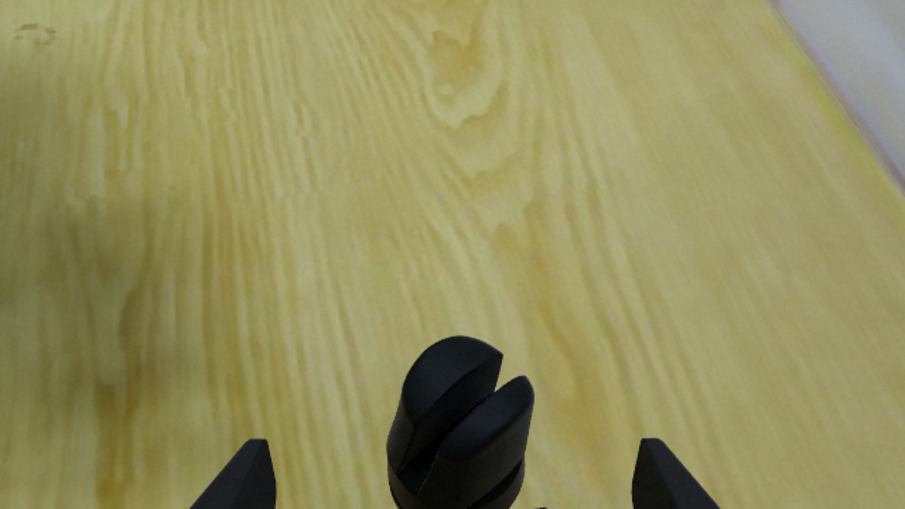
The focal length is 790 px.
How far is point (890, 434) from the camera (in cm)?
31.7
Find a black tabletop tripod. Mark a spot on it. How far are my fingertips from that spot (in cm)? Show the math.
Where the fingertips would meet: at (454, 460), depth ≈ 13.6 cm
Black tabletop tripod: at (446, 407), depth ≈ 12.0 cm
Ahead = object depth − fingertip depth = 12.0 − 13.6 = -1.6 cm
Right of the fingertips ≈ -0.1 cm
Down from the fingertips ≈ -1.2 cm
Straight-line distance = √(ahead² + right² + down²) = √((-1.6)² + (-0.1)² + (-1.2)²) = 2.0 cm
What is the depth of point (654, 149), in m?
0.40
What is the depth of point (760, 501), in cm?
30.3
